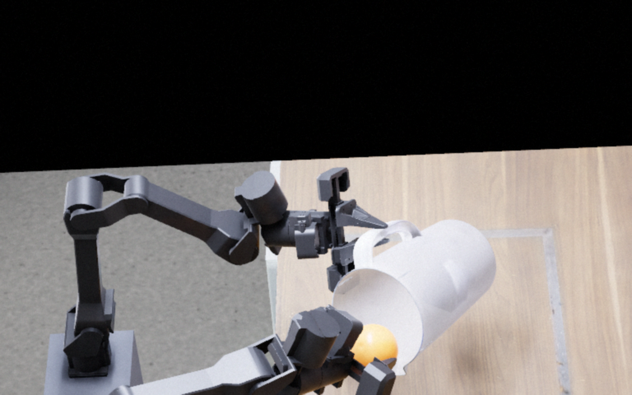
the white pitcher at x=424, y=262 distance from lens (m): 3.44
pixel x=431, y=24 z-depth (m): 1.85
pixel x=459, y=377 z-depth (m): 3.67
